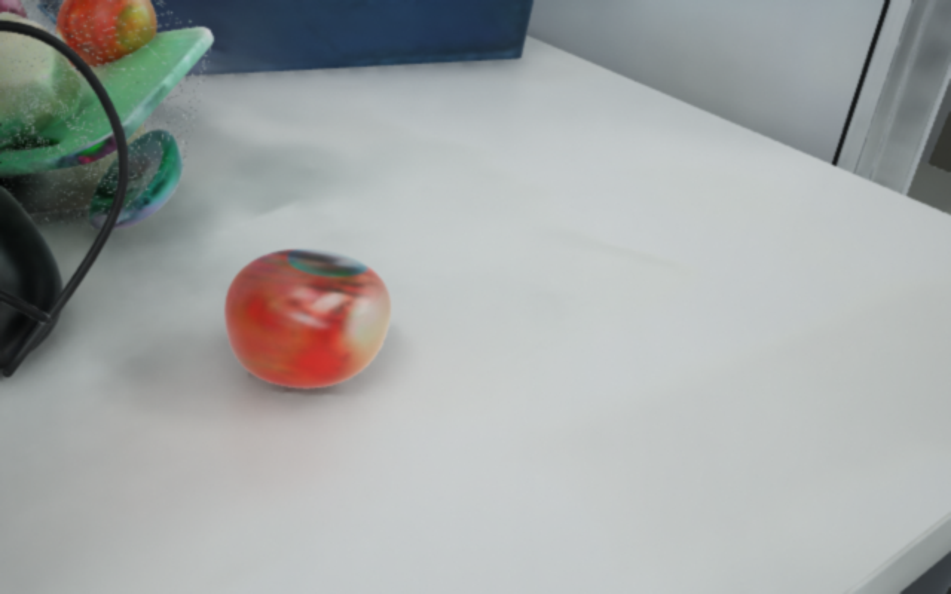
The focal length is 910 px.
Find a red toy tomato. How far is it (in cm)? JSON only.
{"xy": [342, 333], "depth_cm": 31.6}
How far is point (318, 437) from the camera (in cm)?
32.3
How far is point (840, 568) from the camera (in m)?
0.303
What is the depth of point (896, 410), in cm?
39.5
